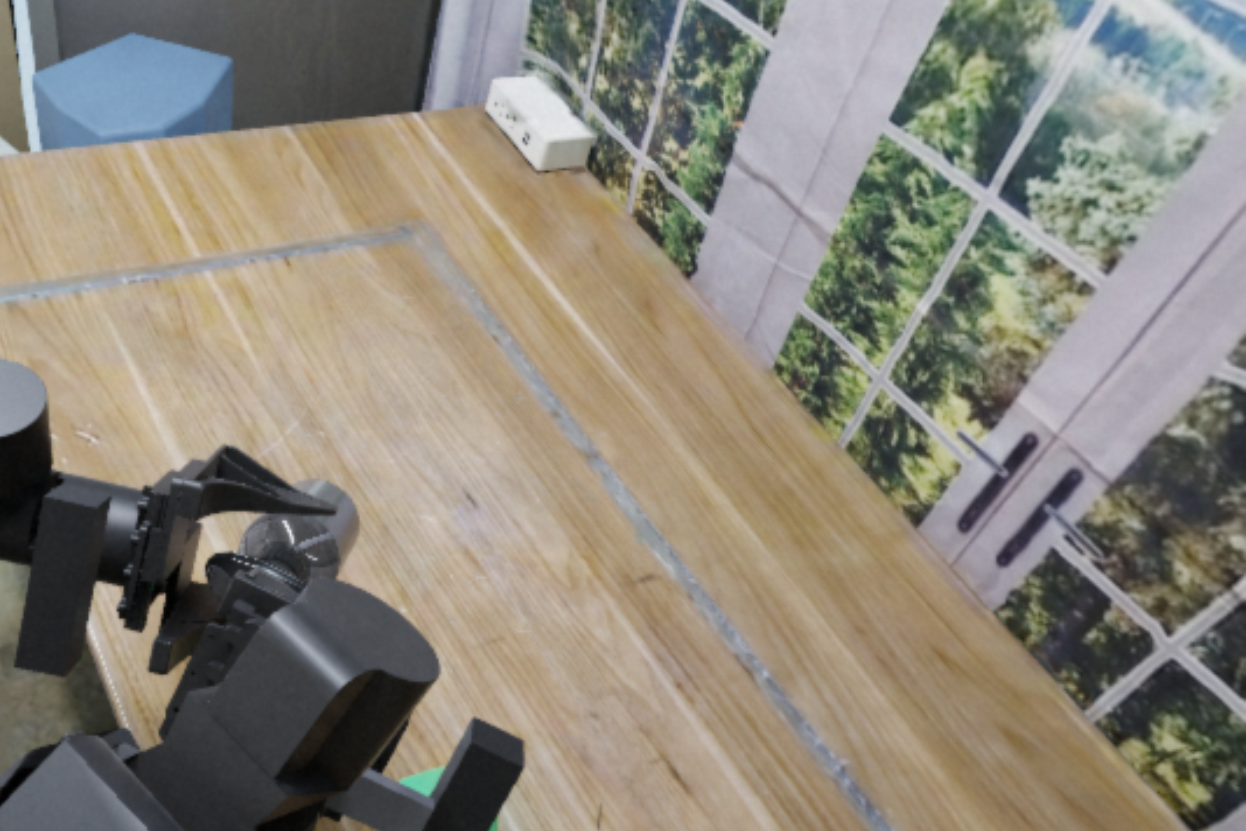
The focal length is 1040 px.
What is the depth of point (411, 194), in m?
1.20
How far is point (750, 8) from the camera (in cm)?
100.8
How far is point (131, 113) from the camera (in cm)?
204.4
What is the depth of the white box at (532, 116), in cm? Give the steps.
Real size ≈ 14.9 cm
Endpoints: (500, 79), (576, 167)
Size in the image = √((576 - 500)² + (167 - 79)²) = 116 px
Distance = focal length · real size / size in the image = 1040 · 14.9 / 116 = 133.6 cm
